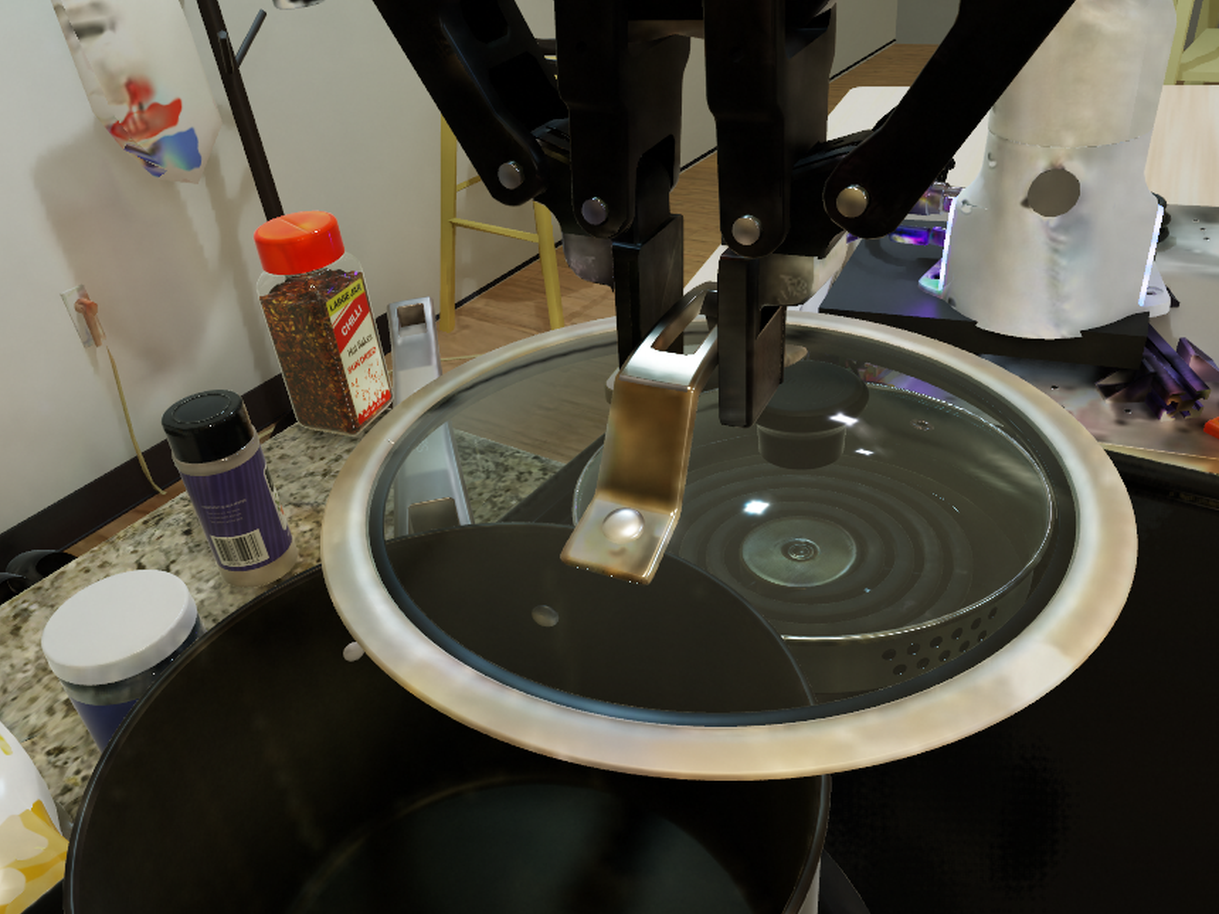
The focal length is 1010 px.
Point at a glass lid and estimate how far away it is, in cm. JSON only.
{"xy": [634, 551], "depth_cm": 19.4}
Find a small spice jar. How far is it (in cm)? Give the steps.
Location: (228, 492)
Endpoints: (201, 524), (279, 497)
Size in pixels = sqrt((279 - 201)^2 + (524 - 497)^2) = 83 px
Actual size: about 4.5 cm
Distance from the camera = focal length * actual size / size in pixels = 1010 * 4.5 / 83 = 54.8 cm
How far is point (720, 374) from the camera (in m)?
0.202
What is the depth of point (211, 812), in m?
0.291
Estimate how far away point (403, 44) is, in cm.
19.4
